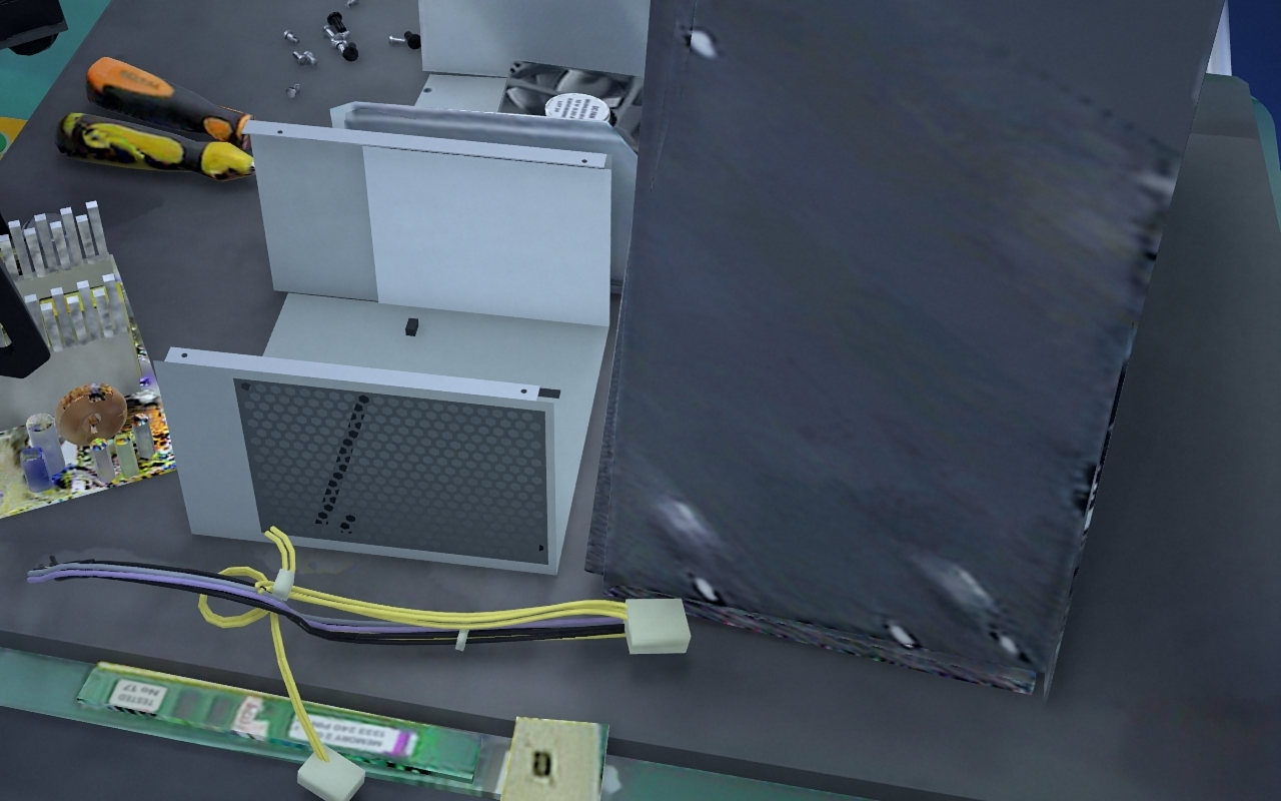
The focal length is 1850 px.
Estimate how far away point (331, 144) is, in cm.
74.1
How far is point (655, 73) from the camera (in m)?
0.516
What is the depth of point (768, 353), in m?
0.576
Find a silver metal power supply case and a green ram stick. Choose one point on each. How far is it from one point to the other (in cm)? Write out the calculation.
Silver metal power supply case: at (348, 389), depth ~ 63.5 cm
Green ram stick: at (125, 682), depth ~ 65.8 cm
Gap across the image ~ 13.3 cm
Depth gap = 65.8 - 63.5 = 2.3 cm
Straight-line distance = sqrt(gap across the image**2 + depth gap**2) = sqrt(13.3**2 + 2.3**2) = 13.5 cm
